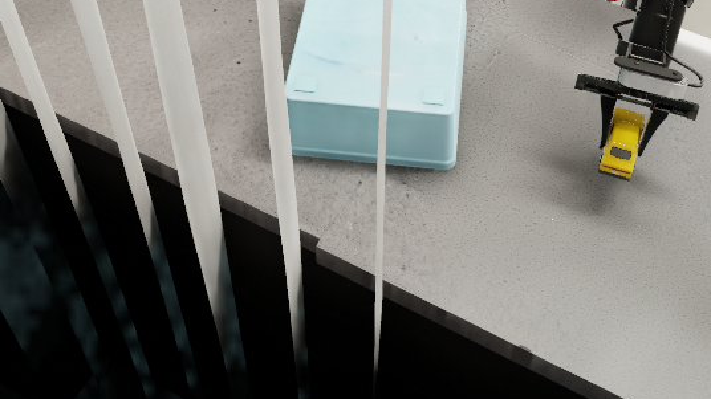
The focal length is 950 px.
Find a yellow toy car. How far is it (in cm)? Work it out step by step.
Position in the image: (610, 158)
Endpoints: (606, 139), (637, 148)
Apparent size = sqrt((637 - 606)^2 + (148 - 139)^2) = 32 px
Real size ≈ 4.1 cm
Distance from the camera = focal length * real size / apparent size = 950 * 4.1 / 32 = 121.7 cm
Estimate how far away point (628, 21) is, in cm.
118.2
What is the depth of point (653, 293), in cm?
115.4
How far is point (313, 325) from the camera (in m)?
1.379
